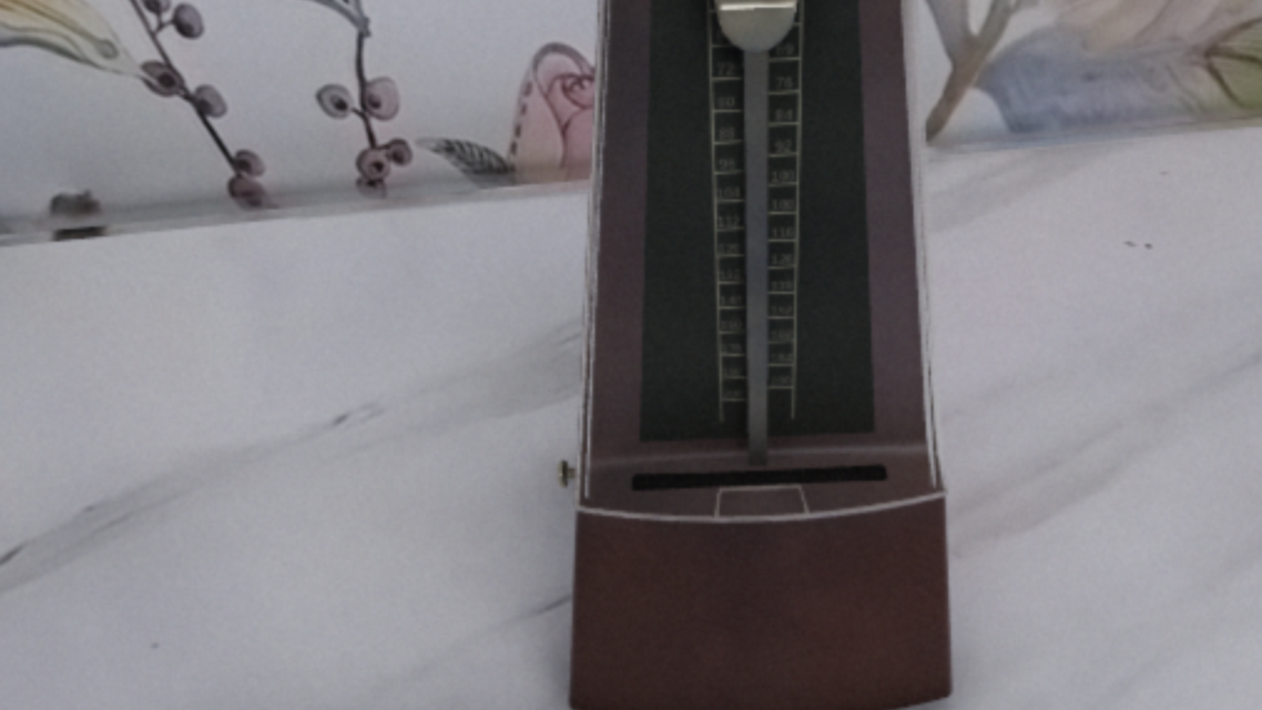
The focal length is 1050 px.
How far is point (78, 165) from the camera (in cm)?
44.2
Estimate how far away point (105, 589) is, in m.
0.290
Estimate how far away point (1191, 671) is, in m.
0.258
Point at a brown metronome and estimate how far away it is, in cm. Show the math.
Position in the image: (817, 392)
Endpoints: (588, 235), (930, 226)
Span in pixels = √((930 − 588)² + (235 − 226)²) = 342 px
True span ≈ 5.6 cm
Depth = focal length × true span / span in pixels = 1050 × 5.6 / 342 = 17.2 cm
